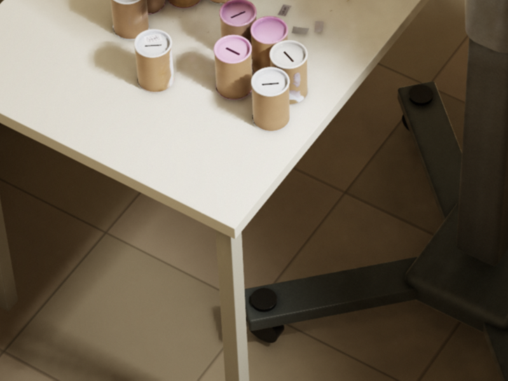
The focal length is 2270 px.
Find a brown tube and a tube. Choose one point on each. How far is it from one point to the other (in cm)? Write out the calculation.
Brown tube: pixel (236, 88), depth ≈ 433.5 cm
Tube: pixel (131, 25), depth ≈ 443.5 cm
Gap across the image ≈ 24.2 cm
Depth gap = 443.5 − 433.5 = 10.0 cm
Total distance = √(gap across the image² + depth gap²) = √(24.2² + 10.0²) = 26.2 cm
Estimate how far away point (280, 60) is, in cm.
429.0
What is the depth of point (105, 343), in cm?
490.1
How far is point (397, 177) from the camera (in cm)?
520.8
